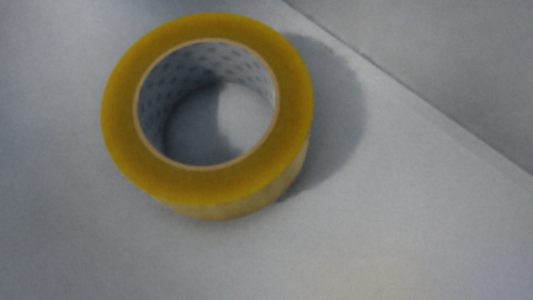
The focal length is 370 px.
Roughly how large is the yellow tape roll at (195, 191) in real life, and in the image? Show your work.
Actual size ≈ 12.3 cm
Opposite edges: (124, 54), (299, 171)
Size in the image = sqrt((299 - 124)^2 + (171 - 54)^2) = 211 px
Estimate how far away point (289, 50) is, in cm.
21.3
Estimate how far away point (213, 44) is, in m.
0.22
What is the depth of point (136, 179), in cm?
19.4
